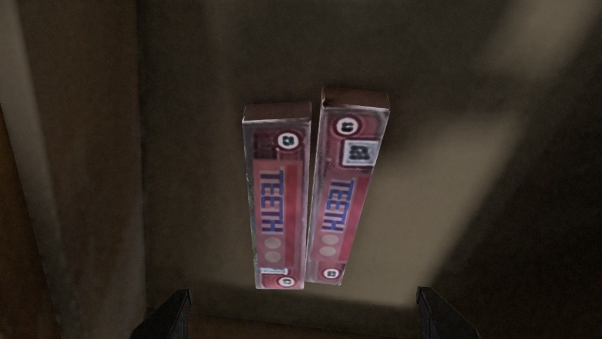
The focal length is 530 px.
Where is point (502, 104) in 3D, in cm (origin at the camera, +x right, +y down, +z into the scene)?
(5.8, -1.9, 15.1)

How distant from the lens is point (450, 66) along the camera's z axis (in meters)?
0.142

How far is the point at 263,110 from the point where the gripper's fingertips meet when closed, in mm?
53

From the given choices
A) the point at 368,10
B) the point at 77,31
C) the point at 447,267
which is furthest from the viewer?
the point at 447,267

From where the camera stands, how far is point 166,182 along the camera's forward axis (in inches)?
6.94

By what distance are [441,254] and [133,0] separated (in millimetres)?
139

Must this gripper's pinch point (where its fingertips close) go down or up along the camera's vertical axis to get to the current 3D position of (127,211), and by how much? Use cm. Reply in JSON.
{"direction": "up", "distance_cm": 2.0}

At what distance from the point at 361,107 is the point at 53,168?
0.260ft

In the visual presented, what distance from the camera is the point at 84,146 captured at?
10.7 centimetres

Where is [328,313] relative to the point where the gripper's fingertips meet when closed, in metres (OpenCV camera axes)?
(0.013, 0.031, 0.100)

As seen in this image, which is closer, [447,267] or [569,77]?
[569,77]

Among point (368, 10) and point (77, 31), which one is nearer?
point (77, 31)

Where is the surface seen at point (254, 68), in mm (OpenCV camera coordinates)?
(-13, -28, 144)

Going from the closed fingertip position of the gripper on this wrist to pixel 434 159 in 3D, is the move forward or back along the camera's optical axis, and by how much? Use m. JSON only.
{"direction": "forward", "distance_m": 0.036}

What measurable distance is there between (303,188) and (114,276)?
62 mm

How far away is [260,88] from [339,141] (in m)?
0.027

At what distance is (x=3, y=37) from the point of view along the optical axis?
0.235ft

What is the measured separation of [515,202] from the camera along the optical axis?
17.9 centimetres

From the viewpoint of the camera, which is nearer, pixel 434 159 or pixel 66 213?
pixel 66 213

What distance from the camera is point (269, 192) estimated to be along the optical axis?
0.165m

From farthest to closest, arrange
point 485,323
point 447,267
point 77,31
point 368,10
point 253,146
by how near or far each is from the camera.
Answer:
point 485,323 > point 447,267 > point 253,146 > point 368,10 > point 77,31

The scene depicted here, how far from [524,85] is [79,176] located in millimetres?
116

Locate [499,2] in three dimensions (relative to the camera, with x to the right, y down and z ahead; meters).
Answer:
(0.049, -0.041, 0.129)

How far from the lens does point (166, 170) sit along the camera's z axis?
6.79 inches

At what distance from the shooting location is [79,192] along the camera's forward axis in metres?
0.108

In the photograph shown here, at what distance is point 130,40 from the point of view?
131mm

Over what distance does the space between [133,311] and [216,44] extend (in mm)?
112
